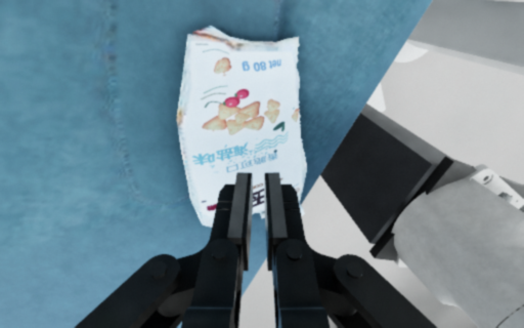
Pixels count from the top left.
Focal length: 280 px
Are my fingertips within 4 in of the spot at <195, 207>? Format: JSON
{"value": false}
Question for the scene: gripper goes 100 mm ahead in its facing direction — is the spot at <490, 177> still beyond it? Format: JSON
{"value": true}
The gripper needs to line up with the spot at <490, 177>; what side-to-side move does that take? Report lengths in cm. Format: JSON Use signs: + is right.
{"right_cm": 30.1}
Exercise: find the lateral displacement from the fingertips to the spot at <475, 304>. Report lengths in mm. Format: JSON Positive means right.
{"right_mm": 224}
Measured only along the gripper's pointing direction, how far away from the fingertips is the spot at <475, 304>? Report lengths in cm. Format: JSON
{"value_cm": 4.1}
